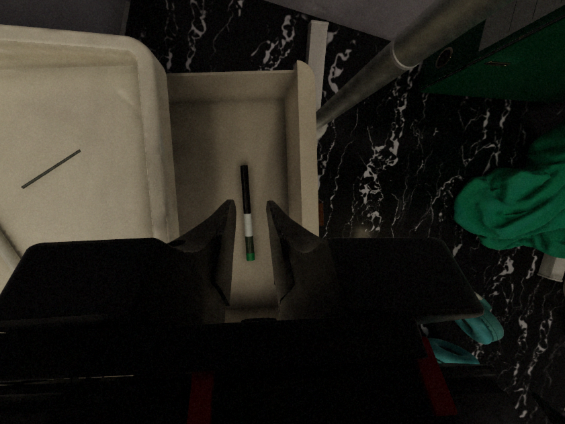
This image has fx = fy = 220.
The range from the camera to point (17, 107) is 146mm.
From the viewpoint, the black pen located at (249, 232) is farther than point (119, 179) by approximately 96mm.
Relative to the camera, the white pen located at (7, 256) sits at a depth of 154mm.
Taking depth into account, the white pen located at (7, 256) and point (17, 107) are 119mm apart.
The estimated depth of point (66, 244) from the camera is 31mm.
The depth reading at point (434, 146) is 464mm.
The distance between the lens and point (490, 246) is 500mm.
